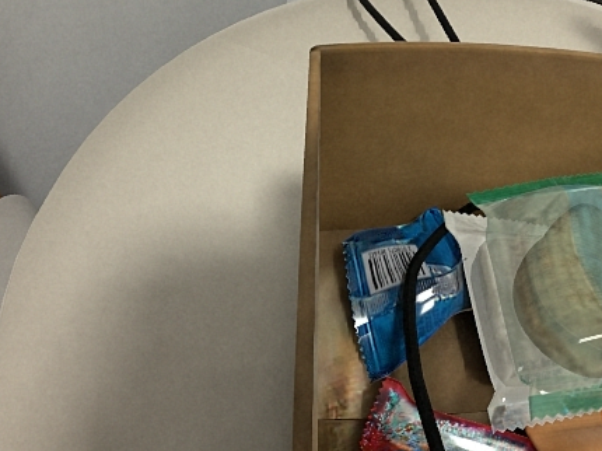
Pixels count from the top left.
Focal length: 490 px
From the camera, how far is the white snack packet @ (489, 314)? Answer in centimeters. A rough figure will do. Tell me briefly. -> Looks like 13 cm.
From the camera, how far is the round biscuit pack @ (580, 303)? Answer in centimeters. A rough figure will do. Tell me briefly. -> Looks like 11 cm.
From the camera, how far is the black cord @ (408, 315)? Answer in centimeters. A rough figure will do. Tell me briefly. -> Looks like 13 cm.
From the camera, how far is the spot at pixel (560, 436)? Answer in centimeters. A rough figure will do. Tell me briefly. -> Looks like 11 cm.
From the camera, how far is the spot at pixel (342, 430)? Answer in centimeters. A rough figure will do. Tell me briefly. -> Looks like 14 cm.
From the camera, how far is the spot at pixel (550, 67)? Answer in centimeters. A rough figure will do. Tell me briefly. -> Looks like 12 cm.
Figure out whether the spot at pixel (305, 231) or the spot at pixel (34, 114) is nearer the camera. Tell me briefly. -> Should be the spot at pixel (305, 231).
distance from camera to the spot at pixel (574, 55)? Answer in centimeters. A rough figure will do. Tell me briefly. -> Roughly 11 cm from the viewpoint.
